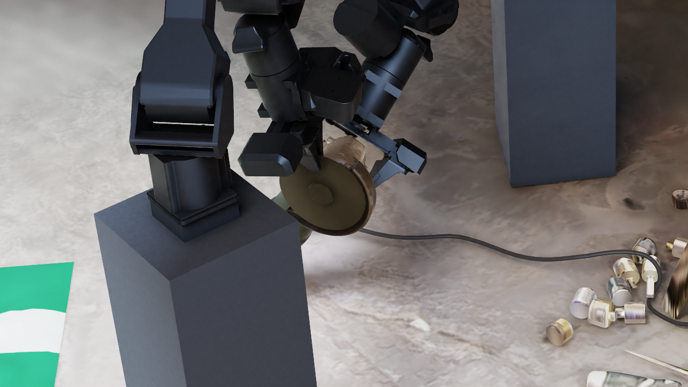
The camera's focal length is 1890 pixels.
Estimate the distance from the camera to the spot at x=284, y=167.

around 1.97 m

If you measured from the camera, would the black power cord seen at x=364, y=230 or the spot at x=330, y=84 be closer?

the spot at x=330, y=84

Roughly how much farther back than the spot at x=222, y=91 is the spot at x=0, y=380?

around 0.56 m

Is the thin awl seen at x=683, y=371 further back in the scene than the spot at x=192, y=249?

yes

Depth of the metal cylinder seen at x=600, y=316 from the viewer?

around 2.24 m

